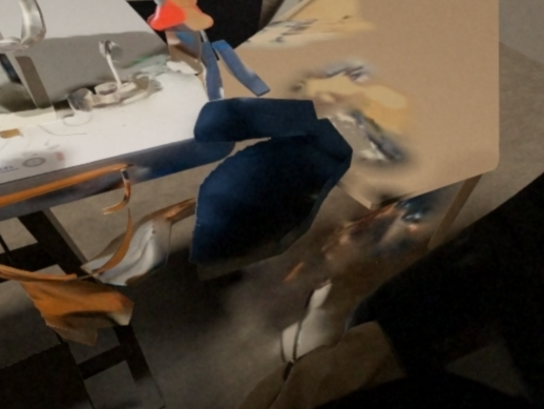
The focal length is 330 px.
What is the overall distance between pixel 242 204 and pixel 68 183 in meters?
0.177

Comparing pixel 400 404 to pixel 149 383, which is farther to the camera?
pixel 149 383

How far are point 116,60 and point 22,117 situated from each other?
0.117m

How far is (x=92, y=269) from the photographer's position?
0.450 metres

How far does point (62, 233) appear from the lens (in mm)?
791

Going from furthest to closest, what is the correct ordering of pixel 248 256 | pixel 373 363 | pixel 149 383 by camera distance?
pixel 149 383 → pixel 373 363 → pixel 248 256

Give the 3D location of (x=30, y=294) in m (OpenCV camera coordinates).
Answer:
(-0.270, 0.118, 0.427)

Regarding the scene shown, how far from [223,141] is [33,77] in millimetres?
255

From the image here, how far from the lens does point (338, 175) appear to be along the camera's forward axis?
0.535 metres

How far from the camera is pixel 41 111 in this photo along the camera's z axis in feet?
1.471

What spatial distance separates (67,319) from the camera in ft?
1.486

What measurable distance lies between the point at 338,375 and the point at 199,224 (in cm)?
37.5

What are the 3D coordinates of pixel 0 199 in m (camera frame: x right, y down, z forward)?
(-0.235, 0.007, 0.355)

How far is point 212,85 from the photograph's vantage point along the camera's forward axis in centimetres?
48.3

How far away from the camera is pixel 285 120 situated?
1.546ft

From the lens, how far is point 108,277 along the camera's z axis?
0.439 m

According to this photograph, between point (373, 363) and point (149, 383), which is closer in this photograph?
point (373, 363)
